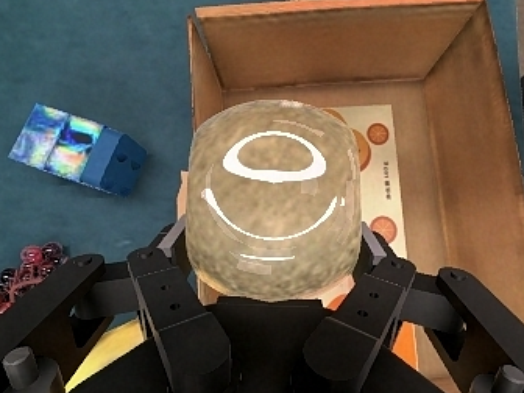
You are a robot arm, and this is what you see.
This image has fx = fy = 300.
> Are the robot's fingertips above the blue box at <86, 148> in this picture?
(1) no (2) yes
(1)
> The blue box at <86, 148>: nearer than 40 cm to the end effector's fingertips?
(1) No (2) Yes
(2)
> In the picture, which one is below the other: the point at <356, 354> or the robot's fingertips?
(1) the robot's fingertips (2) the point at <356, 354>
(2)
